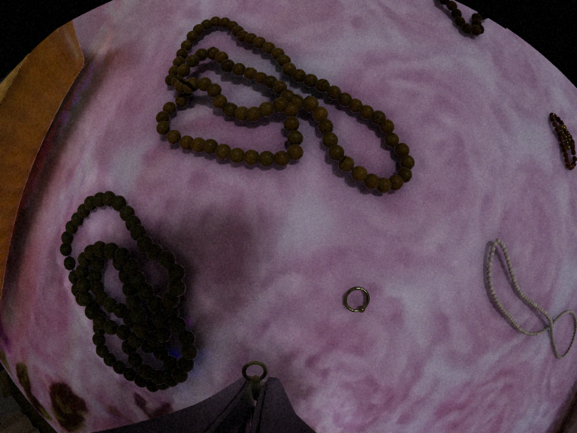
end effector tip to the white pearl necklace located at (529, 333) distance: 18.1cm
the dark bead bracelet located at (478, 30) distance from fingertips: 26.3cm
the reddish-brown bead bracelet located at (553, 117) lateral offset from jaws: 23.2cm right
the dark bead necklace located at (152, 380) sideways distance from gripper: 5.9cm left
the brown bead necklace located at (290, 107) sideways correction: 1.2cm right
